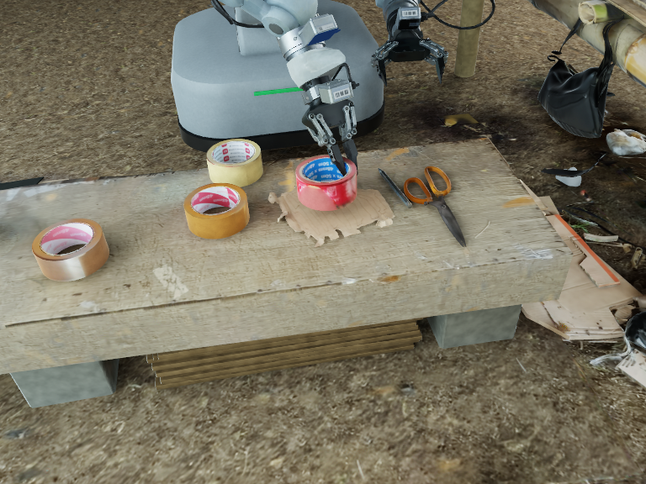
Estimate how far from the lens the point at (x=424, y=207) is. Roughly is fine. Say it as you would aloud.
Thirty-nine inches
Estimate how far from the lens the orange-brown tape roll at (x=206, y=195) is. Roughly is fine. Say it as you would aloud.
Thirty-nine inches
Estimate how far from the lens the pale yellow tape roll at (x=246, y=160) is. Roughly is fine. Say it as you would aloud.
Forty-one inches
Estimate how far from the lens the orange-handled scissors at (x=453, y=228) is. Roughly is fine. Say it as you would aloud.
Thirty-seven inches
